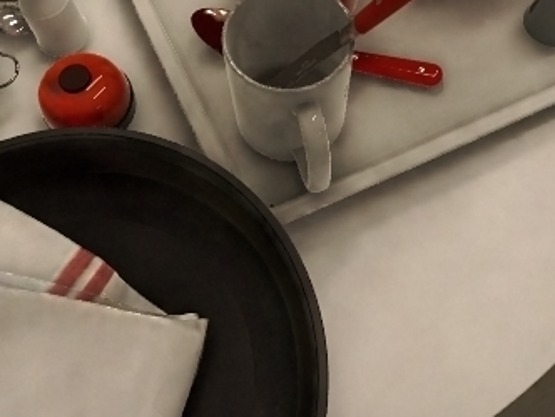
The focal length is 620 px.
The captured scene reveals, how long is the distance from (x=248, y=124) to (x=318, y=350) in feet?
0.522

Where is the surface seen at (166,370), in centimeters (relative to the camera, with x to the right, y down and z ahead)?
(-6.6, 9.6, 37.0)

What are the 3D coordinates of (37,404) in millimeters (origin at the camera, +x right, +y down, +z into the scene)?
(-126, 102, 327)

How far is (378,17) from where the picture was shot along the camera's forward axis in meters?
0.346

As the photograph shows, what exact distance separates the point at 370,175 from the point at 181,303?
15.3cm

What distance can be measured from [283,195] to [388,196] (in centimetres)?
7.5

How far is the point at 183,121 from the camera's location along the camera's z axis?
1.544ft

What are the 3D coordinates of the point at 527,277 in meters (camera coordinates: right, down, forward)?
(0.167, 0.046, 0.420)

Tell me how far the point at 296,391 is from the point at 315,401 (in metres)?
0.033

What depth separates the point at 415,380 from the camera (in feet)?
1.308

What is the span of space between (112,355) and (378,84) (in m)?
0.271

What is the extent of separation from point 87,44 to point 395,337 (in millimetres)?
327

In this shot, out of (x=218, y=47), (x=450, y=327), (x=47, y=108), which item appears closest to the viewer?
(x=450, y=327)

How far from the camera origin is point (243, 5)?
1.270ft

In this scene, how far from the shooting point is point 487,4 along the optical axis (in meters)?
0.492

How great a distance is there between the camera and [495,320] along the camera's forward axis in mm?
410

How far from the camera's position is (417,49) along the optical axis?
48.0 centimetres

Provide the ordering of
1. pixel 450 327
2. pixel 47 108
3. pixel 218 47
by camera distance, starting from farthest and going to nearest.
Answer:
pixel 218 47 → pixel 47 108 → pixel 450 327

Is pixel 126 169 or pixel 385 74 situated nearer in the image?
pixel 126 169

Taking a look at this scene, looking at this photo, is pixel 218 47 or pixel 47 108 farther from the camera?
pixel 218 47

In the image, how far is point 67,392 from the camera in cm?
33.5

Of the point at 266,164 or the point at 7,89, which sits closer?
the point at 266,164

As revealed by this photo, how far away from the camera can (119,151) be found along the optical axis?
0.417 metres
